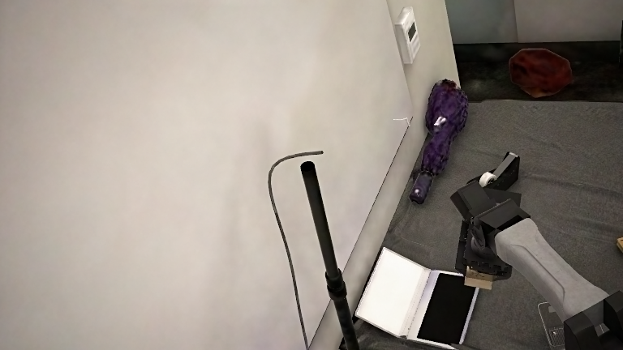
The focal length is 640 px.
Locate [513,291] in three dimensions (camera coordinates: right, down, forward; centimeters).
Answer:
(44.0, 25.4, 140.5)

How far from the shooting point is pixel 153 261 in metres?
0.881

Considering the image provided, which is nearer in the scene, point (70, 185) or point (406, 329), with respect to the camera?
point (70, 185)

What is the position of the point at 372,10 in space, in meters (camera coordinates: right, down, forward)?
(0.139, -0.374, 1.460)

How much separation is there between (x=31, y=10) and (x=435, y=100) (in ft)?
4.257

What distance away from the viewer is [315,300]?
1.314 m

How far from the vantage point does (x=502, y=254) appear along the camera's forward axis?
3.287 feet

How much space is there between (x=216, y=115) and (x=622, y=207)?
1007 mm

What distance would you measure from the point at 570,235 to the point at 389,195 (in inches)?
17.20

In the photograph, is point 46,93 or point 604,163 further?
point 604,163

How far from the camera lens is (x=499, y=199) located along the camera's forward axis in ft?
3.855

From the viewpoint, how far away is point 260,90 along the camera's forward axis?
3.550 feet

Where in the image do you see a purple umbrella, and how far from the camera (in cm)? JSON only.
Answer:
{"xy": [450, 121], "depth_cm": 178.0}

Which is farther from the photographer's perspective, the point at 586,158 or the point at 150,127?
the point at 586,158

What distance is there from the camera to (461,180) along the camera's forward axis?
1.695 metres

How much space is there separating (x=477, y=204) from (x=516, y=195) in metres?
0.127

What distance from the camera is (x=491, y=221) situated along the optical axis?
101.6cm

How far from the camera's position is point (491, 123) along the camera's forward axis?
1818 mm
